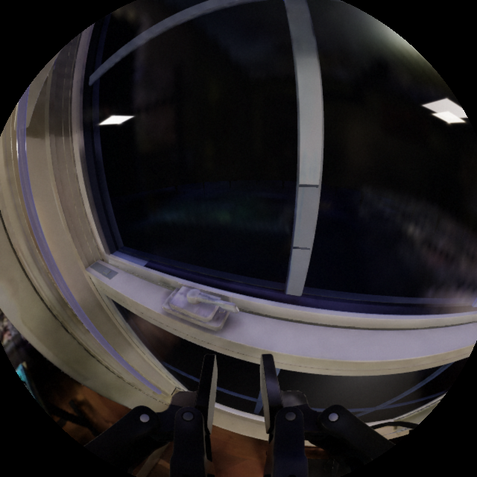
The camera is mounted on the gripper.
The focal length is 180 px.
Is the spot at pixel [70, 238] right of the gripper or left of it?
left
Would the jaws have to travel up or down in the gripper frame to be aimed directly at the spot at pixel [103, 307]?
down
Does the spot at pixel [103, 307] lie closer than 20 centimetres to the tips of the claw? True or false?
false
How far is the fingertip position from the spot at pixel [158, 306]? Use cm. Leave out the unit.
9.9
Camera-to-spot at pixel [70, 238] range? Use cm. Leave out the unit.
17.8
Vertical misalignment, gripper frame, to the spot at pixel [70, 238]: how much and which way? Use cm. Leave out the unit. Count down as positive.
-5.8
